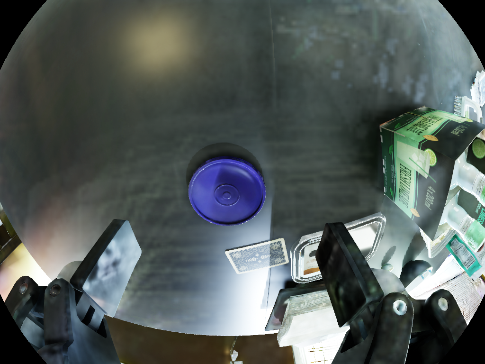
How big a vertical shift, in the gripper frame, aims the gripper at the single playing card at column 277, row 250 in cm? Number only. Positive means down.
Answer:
15.1
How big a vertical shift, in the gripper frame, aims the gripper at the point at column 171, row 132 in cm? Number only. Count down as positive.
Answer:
-2.1
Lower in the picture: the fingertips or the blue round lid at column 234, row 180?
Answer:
the fingertips
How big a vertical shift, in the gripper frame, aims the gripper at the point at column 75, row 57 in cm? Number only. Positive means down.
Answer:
-14.0
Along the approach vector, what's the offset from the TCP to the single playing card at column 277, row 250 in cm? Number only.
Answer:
12.0
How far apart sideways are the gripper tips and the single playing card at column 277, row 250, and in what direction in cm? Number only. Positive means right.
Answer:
6.0
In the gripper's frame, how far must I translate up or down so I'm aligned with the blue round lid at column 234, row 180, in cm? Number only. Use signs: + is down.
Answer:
3.3
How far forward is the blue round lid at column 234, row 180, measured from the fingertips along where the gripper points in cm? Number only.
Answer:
11.3
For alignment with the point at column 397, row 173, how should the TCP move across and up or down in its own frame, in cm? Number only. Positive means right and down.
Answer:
20.0, 1.3
